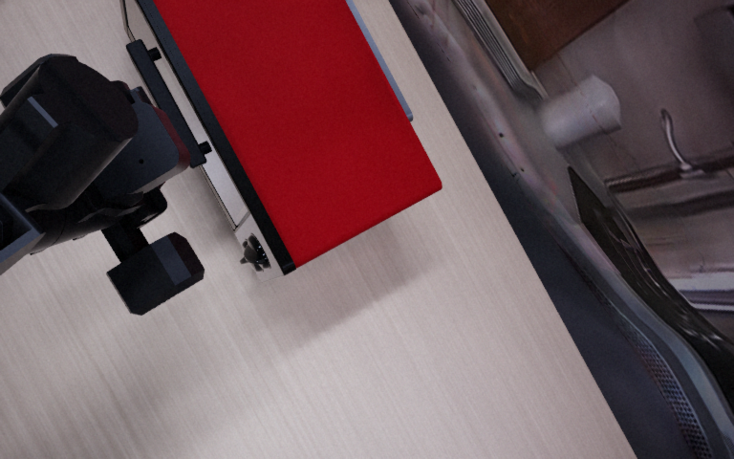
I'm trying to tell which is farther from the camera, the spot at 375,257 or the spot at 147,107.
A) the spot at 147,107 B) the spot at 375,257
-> B
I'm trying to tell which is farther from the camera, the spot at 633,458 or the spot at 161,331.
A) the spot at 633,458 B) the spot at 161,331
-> A
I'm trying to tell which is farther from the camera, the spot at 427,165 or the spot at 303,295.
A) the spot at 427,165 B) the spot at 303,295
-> B
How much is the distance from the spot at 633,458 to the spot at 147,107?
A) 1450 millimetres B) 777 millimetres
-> B
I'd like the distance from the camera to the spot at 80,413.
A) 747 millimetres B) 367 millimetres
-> A
